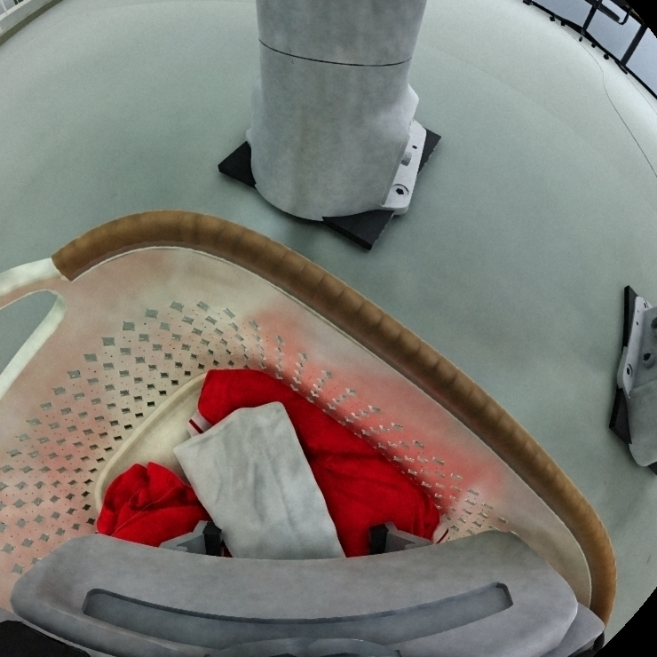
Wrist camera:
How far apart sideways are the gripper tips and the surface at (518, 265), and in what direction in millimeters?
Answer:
233 millimeters right
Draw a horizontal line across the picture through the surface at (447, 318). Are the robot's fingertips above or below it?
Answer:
below
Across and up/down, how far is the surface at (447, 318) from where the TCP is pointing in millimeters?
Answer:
130 millimeters right; 133 millimeters up
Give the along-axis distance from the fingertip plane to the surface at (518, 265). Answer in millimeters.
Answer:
88 millimeters
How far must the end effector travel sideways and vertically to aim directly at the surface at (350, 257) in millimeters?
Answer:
49 millimeters right; 186 millimeters up
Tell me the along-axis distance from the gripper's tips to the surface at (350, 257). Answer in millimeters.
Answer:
87 millimeters
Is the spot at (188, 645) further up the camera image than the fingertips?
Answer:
no
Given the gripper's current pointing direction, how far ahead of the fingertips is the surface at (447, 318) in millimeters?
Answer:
76 millimeters
